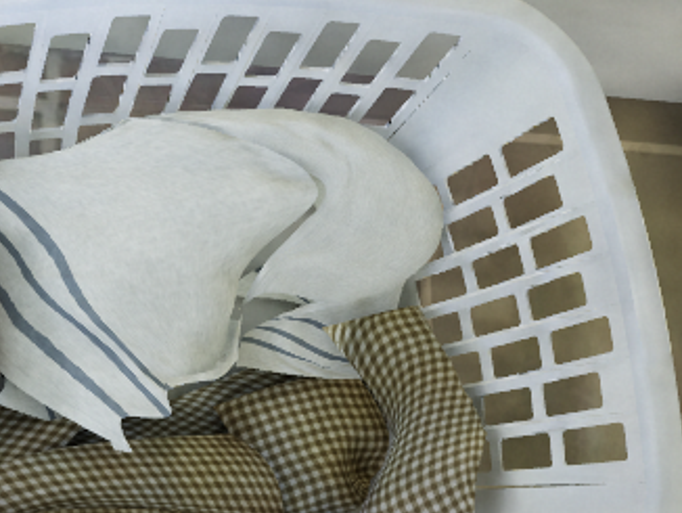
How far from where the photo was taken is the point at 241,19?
92.7 centimetres

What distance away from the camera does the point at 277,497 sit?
90.5cm

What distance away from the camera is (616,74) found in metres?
1.07

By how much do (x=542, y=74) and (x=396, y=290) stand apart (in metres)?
0.21

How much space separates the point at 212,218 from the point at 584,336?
36.8 centimetres

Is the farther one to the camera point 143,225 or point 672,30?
point 672,30

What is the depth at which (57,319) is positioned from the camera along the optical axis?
0.84 metres

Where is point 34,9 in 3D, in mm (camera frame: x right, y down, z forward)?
(-170, -137, 714)

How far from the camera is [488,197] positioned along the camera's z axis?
89.9 cm

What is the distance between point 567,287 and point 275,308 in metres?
0.26

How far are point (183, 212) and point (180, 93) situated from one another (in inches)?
3.09

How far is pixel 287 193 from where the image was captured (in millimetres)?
876

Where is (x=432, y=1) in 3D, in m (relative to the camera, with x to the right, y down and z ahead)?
(0.056, -0.158, 0.795)

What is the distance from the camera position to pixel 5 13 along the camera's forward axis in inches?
27.92

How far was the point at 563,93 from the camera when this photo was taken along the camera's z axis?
2.689 feet
